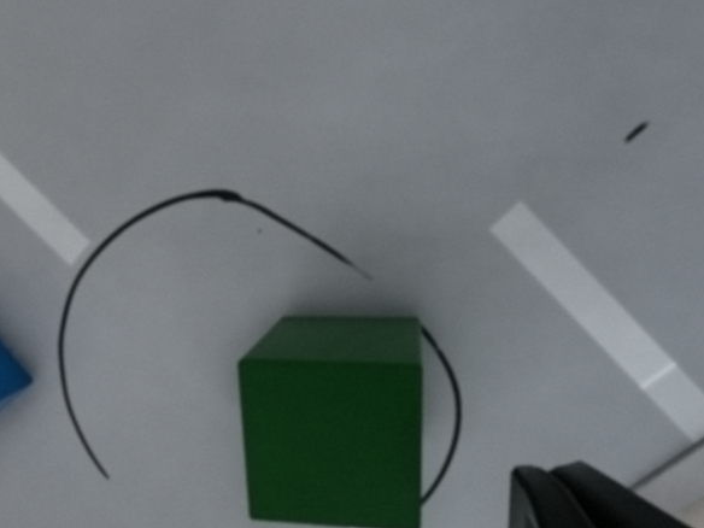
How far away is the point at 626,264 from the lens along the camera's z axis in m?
0.16

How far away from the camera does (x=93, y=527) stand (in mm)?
200

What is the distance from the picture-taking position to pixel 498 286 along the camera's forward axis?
167mm

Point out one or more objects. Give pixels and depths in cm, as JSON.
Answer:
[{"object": "green cube", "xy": [321, 458], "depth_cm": 13.0}]

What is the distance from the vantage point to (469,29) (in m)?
0.16

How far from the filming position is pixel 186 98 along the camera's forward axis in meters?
0.17

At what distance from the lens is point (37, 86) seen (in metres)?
0.17

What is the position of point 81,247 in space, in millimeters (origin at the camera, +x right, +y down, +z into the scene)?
(-100, -5, 182)

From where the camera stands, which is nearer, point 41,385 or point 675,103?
point 675,103

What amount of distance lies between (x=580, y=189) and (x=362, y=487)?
0.358ft

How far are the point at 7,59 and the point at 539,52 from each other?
173mm

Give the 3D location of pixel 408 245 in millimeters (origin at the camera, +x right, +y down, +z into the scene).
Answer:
(18, -5, 168)

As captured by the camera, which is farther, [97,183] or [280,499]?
[97,183]

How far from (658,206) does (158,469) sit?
7.82 inches

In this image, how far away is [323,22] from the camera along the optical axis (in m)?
0.16

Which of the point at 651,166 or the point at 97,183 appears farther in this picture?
the point at 97,183

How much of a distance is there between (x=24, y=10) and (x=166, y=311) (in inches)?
4.34

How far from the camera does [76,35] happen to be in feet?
0.56
